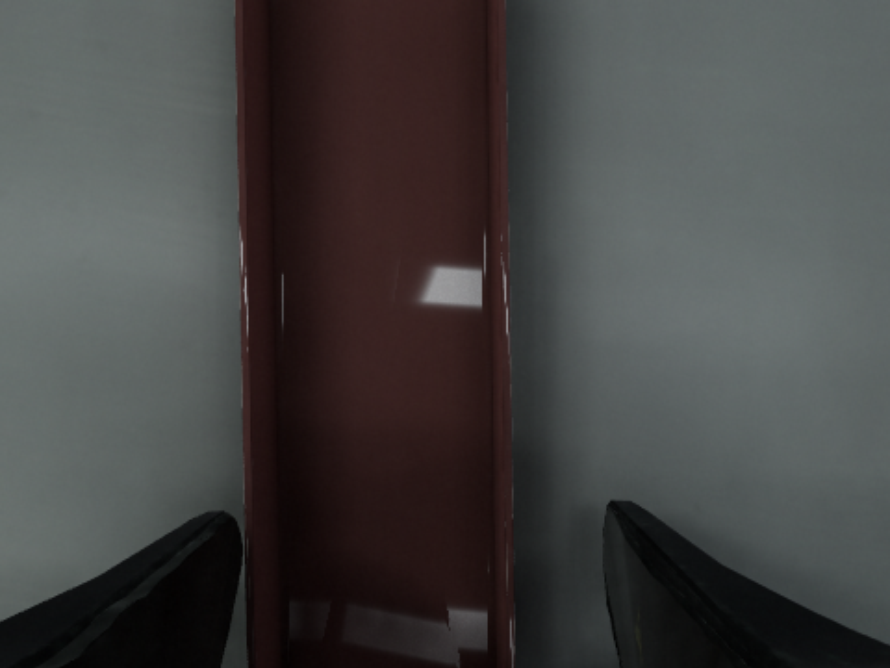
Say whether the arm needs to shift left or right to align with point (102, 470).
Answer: Left
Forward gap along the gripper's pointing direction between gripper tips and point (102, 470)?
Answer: 1.7cm
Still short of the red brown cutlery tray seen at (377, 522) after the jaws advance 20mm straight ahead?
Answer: No
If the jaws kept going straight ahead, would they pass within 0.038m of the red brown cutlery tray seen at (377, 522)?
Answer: Yes
